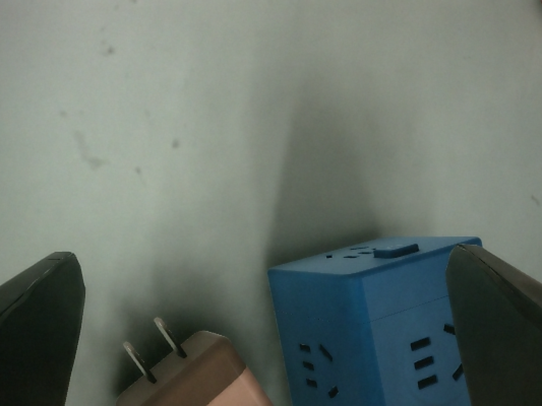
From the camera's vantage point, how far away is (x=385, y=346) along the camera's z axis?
220 mm

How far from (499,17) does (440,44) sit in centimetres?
4.0

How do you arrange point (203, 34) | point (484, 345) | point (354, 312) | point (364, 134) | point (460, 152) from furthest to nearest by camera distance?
point (460, 152) → point (364, 134) → point (203, 34) → point (354, 312) → point (484, 345)

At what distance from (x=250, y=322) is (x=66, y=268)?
0.137 metres

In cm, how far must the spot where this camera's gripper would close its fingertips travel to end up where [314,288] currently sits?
9.6

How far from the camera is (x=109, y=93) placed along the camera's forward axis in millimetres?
245

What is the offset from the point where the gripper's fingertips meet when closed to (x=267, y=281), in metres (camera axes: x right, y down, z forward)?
(0.000, 0.022, 0.128)

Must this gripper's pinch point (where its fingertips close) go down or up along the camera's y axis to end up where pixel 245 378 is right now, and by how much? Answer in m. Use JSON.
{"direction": "down", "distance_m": 0.050}

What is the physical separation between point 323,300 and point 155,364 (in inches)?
2.58

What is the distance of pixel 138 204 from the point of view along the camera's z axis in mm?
248

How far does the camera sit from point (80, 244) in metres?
0.238

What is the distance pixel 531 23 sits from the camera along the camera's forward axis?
34.0 cm

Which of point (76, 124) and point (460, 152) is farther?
point (460, 152)

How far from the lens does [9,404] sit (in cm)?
10.8

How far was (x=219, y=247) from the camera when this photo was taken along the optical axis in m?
0.261

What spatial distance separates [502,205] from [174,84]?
16.6 cm

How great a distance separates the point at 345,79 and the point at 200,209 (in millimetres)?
84

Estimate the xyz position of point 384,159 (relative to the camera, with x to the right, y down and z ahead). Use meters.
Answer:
(0.048, -0.018, 0.297)

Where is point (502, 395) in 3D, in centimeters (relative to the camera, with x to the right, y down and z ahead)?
(3.9, 3.2, 11.6)

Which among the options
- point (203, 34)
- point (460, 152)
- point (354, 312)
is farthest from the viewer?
point (460, 152)

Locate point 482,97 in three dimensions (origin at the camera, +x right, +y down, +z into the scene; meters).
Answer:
(0.098, -0.049, 0.324)

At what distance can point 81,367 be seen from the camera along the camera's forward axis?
0.236m

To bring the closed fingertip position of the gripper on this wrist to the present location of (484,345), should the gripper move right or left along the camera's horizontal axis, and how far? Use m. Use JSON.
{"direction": "right", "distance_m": 0.039}

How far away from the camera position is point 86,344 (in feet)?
0.779

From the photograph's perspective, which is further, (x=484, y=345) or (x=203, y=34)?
(x=203, y=34)

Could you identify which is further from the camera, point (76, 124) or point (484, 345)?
point (76, 124)

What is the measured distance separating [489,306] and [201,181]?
6.06 inches
